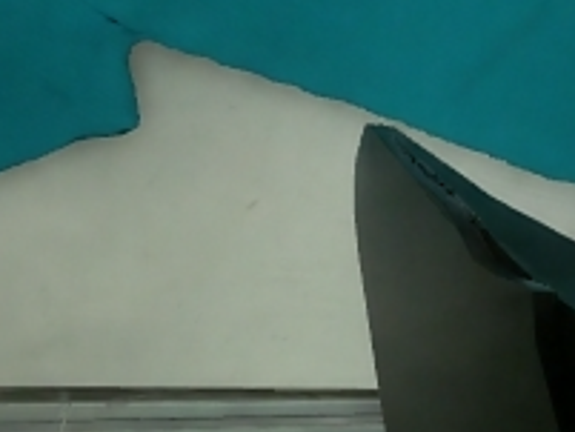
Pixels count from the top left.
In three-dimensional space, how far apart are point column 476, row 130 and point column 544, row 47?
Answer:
5.9cm.
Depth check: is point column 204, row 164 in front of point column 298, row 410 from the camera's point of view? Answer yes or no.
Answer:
Yes.
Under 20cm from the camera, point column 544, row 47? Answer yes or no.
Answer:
No.
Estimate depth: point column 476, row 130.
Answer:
48.0cm.
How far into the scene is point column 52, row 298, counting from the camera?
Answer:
41.4cm.
